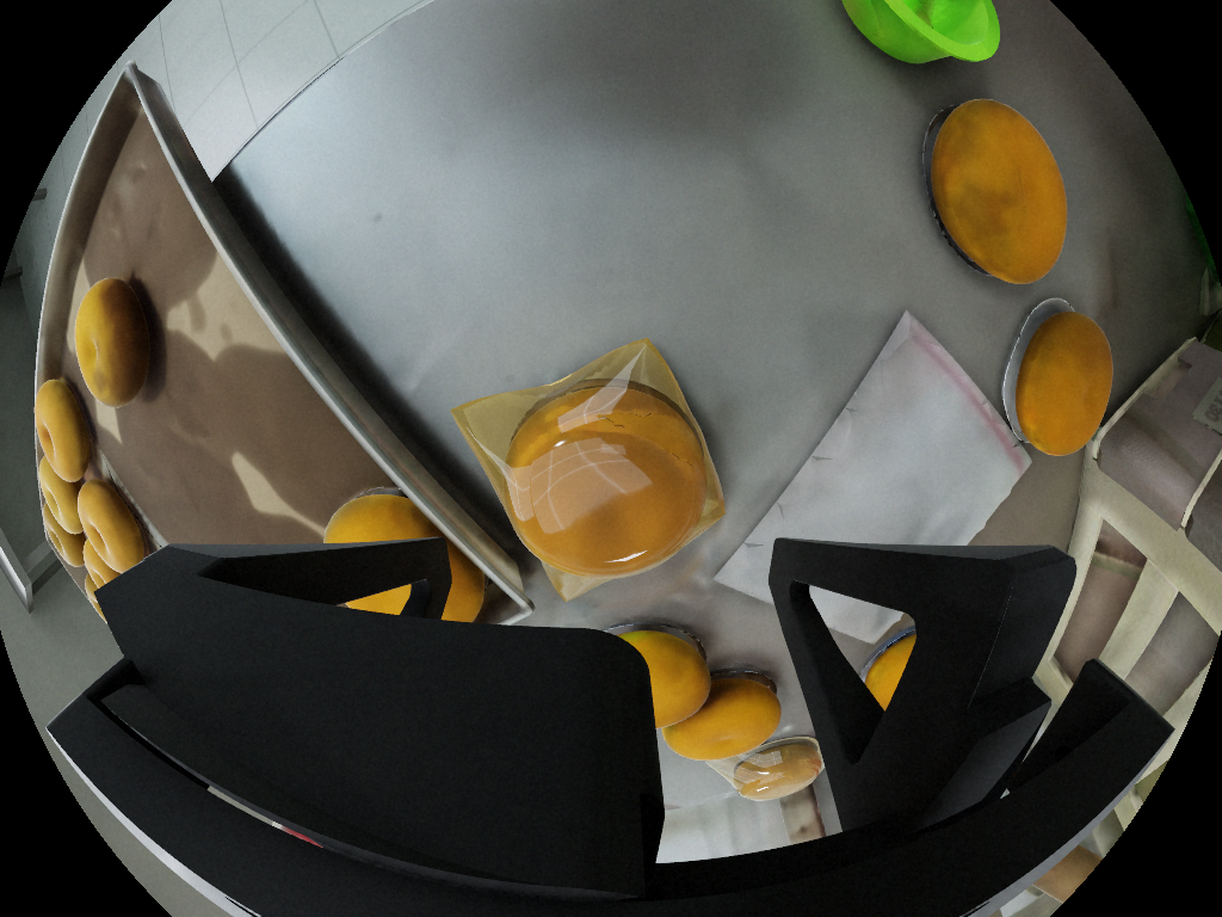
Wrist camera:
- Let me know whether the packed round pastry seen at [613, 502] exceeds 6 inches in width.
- no
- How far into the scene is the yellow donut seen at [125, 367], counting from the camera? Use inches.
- 5.1 inches
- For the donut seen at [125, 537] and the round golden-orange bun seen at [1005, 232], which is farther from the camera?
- the donut
